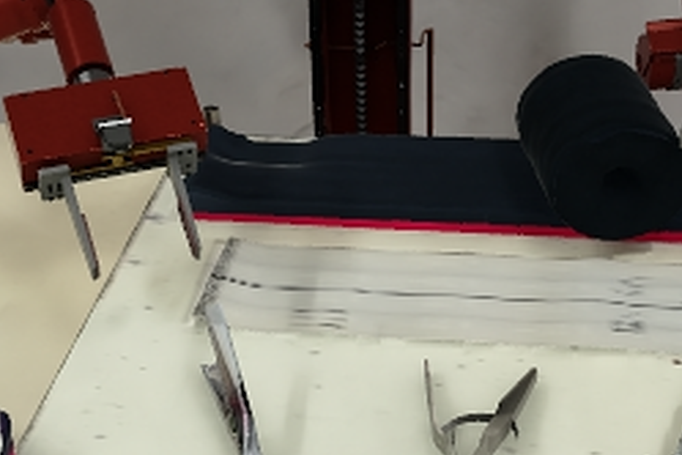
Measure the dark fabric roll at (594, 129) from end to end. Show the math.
Real size ≈ 19.3 cm
Edge pixels: (560, 60), (646, 232)
Apparent size = √((646 - 560)² + (232 - 60)²) = 192 px
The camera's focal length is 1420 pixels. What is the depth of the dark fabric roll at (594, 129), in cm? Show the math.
Depth = focal length · real size / apparent size = 1420 · 19.3 / 192 = 142.7 cm
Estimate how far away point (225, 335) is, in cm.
114.6
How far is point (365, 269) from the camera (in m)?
1.375
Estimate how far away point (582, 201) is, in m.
1.325
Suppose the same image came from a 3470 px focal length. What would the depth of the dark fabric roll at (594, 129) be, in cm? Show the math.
Depth = focal length · real size / apparent size = 3470 · 19.3 / 192 = 348.8 cm
